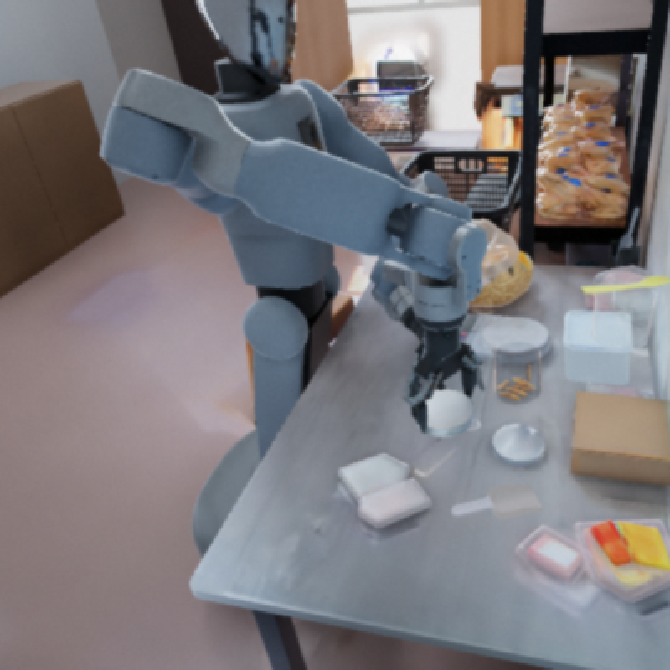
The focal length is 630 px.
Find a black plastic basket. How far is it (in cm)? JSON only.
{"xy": [422, 158], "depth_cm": 243.7}
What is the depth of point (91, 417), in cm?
250.3
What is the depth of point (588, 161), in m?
1.698
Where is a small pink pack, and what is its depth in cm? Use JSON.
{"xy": [545, 540], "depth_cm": 92.1}
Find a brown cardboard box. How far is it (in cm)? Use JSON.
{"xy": [605, 451], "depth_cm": 101.8}
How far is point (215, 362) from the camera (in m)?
2.754
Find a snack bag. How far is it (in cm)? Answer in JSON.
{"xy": [551, 190], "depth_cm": 168.0}
